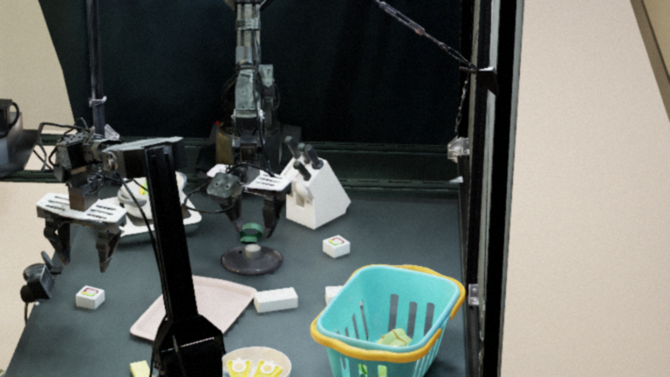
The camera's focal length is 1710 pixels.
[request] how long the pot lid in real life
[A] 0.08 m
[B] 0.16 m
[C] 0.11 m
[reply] [C]
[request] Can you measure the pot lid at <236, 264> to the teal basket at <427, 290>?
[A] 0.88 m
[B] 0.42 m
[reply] [B]
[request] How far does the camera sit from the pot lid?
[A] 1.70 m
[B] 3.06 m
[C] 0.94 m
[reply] [B]
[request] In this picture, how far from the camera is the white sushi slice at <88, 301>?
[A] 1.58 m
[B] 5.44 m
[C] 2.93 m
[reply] [C]
